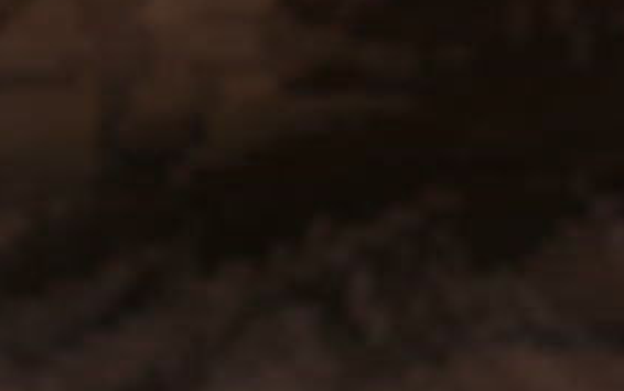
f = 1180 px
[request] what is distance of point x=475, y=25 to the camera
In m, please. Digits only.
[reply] 0.064
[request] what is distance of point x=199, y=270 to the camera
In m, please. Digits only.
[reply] 0.071
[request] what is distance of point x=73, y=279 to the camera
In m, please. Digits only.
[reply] 0.071
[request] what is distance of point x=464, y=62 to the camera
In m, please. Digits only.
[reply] 0.065
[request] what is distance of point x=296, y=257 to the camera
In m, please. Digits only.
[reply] 0.072
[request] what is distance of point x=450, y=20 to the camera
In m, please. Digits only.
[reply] 0.065
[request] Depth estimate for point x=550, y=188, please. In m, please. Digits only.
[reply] 0.069
